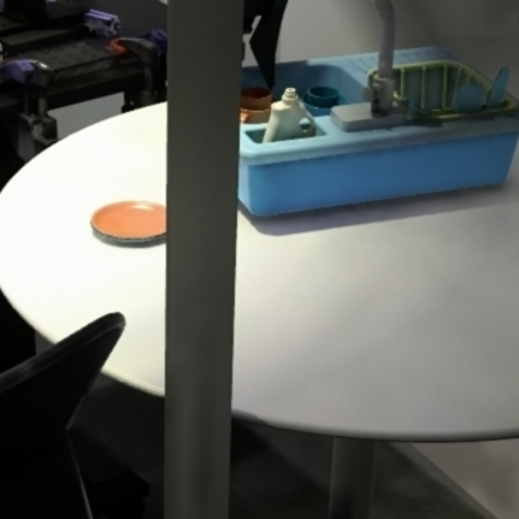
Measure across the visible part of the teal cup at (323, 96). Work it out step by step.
Real size ~ 3.9 cm
Edges: (308, 96), (339, 96)
Size in pixels = 339 - 308 = 31 px
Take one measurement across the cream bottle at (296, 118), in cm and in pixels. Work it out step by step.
Real size ~ 5.3 cm
Edges: (268, 122), (312, 117)
Size in pixels = sqrt((312 - 268)**2 + (122 - 117)**2) = 44 px
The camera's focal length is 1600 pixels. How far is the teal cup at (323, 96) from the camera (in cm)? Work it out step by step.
Depth = focal length * real size / size in pixels = 1600 * 3.9 / 31 = 201.3 cm
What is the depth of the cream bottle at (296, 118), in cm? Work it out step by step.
Depth = focal length * real size / size in pixels = 1600 * 5.3 / 44 = 192.7 cm
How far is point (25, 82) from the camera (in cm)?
220.9
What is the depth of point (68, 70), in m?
2.321
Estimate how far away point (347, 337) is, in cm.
165.9
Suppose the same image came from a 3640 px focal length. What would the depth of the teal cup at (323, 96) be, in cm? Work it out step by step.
Depth = focal length * real size / size in pixels = 3640 * 3.9 / 31 = 457.9 cm
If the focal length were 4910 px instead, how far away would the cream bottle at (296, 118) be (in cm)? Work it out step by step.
Depth = focal length * real size / size in pixels = 4910 * 5.3 / 44 = 591.4 cm
